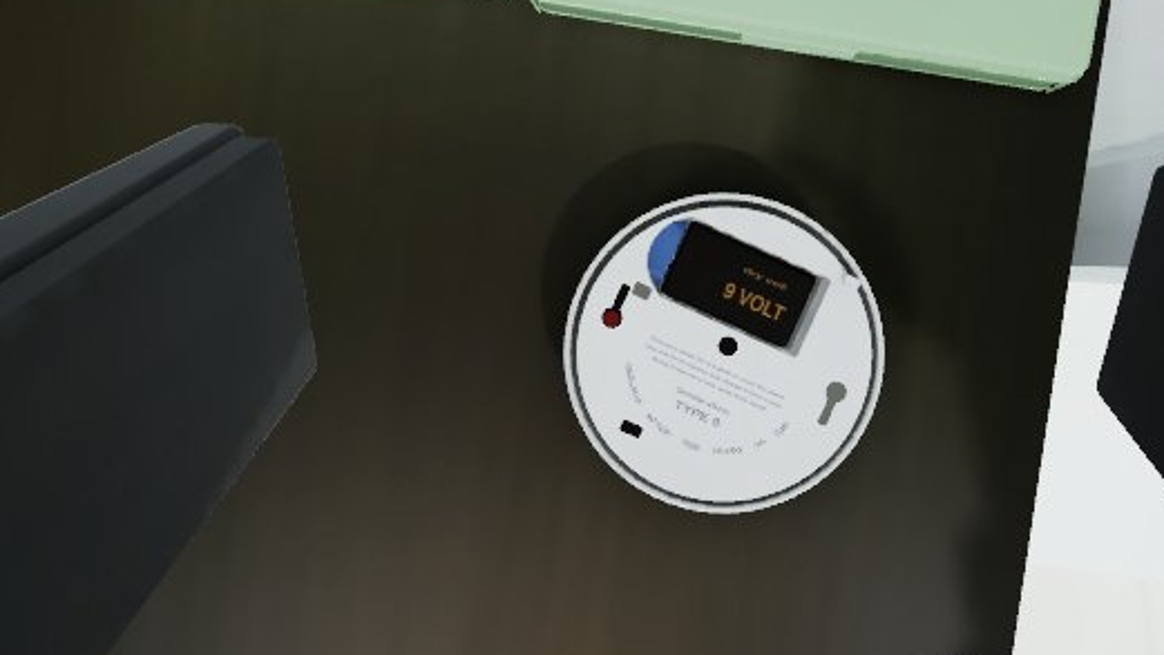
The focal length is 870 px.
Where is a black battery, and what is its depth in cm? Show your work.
Position in the image: (736, 298)
Endpoints: (674, 255), (801, 313)
Span in pixels = √((801 - 674)² + (313 - 255)²) = 140 px
True span ≈ 4.4 cm
Depth = focal length × true span / span in pixels = 870 × 4.4 / 140 = 27.3 cm
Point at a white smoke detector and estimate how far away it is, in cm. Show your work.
Position in the image: (640, 401)
Endpoints: (563, 353), (884, 353)
Span in pixels = 884 - 563 = 321 px
True span ≈ 10.3 cm
Depth = focal length × true span / span in pixels = 870 × 10.3 / 321 = 27.9 cm
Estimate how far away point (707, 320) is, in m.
0.274
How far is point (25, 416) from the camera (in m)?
0.045
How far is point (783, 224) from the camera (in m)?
0.273
